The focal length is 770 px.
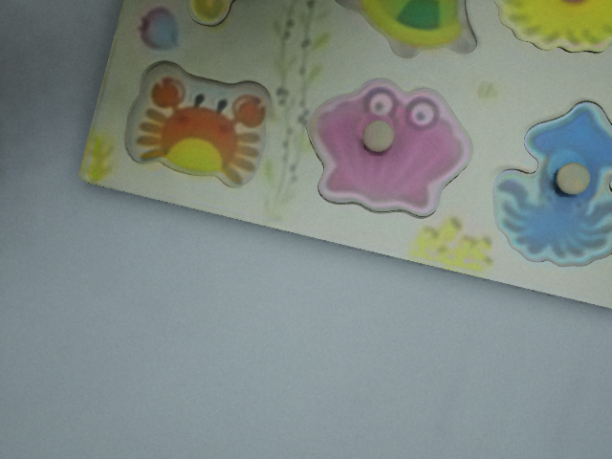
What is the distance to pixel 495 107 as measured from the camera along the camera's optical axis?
0.304 metres

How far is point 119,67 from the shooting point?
321 millimetres

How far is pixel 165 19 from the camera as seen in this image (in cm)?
32.0

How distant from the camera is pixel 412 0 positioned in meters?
0.313

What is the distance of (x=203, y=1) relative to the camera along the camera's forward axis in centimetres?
31.8

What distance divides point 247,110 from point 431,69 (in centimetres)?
7.7

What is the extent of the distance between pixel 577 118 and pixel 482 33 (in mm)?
50

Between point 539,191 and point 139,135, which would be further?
point 139,135

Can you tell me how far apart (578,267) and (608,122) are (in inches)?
2.27

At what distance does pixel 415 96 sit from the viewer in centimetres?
30.7

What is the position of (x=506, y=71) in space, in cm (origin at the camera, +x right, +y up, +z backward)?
(7.9, 6.3, -30.4)

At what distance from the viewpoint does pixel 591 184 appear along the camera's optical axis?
29.8cm

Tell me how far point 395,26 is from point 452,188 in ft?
0.233

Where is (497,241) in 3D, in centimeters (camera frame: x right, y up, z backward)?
(7.5, -0.5, -30.1)

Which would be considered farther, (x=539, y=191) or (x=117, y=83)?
(x=117, y=83)

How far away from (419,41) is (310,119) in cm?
5.4

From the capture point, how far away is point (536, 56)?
30.3cm

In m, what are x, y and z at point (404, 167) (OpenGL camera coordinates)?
(0.039, 0.025, -0.306)

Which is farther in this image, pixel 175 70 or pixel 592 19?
pixel 175 70

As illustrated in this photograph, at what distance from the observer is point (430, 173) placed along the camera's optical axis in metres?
0.305

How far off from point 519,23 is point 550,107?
1.41 inches
